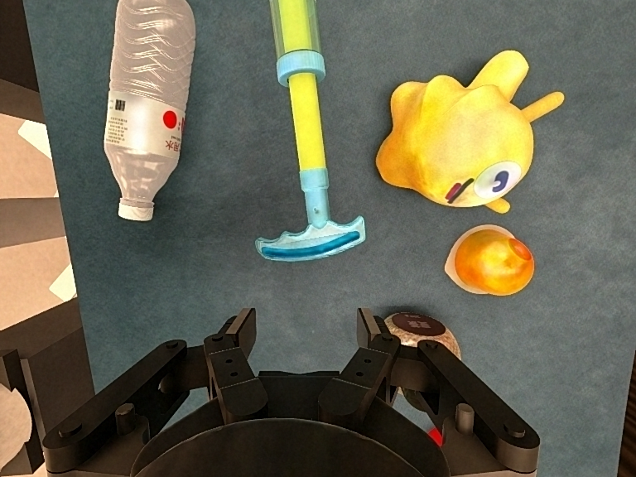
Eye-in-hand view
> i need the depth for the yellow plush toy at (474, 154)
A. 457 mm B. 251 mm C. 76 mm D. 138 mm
B
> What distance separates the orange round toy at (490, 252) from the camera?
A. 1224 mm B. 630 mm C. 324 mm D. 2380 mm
C
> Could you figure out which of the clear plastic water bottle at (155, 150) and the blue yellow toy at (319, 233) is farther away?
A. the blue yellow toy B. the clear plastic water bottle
B
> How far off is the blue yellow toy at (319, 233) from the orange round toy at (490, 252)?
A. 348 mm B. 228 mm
B
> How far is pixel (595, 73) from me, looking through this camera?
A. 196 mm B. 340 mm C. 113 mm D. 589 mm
B
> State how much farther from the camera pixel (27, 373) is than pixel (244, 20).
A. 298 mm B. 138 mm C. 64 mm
C
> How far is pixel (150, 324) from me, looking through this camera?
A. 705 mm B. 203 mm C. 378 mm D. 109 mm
C
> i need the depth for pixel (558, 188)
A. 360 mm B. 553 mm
A
